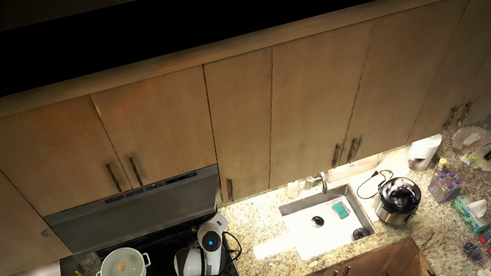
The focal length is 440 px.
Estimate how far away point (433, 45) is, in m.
1.86
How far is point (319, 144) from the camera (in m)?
2.15
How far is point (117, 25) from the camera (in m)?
1.50
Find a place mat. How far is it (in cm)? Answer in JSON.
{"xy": [470, 158], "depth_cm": 294.9}
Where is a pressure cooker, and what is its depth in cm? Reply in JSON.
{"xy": [397, 191], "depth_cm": 268.1}
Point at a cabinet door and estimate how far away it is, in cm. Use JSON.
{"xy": [316, 64], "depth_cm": 169.2}
